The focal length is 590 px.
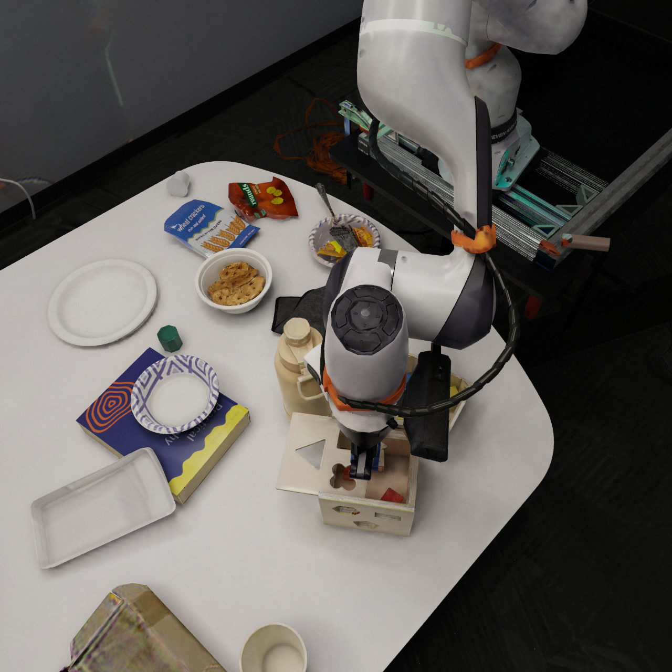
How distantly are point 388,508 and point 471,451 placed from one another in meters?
0.253

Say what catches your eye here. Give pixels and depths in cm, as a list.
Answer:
- patterned bowl [182, 390]: 106.1 cm
- red chips bag [283, 206]: 132.6 cm
- white plastic tray [105, 505]: 96.8 cm
- white paper plate [77, 310]: 122.2 cm
- blue snack bag [204, 234]: 128.8 cm

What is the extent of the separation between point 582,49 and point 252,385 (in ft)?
3.798

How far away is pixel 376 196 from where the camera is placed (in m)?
2.396

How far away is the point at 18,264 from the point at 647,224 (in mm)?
2136

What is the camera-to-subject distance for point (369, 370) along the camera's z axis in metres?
0.562

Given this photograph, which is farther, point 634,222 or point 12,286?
point 634,222

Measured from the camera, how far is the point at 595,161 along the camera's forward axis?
49.33 inches

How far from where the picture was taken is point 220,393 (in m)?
1.058

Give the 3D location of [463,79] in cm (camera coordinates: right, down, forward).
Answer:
(12.5, -25.2, 58.0)

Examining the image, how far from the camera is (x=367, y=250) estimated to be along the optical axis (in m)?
0.646

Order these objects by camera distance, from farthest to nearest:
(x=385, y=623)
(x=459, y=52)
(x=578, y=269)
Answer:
(x=578, y=269) → (x=385, y=623) → (x=459, y=52)

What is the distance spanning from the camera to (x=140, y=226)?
1.346 m

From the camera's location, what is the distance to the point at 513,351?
58.1cm

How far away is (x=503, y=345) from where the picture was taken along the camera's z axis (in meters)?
1.138

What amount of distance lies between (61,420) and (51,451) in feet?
0.195

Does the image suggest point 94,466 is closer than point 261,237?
Yes

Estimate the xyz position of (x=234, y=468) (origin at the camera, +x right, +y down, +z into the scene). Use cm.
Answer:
(-17.6, 23.0, 102.6)
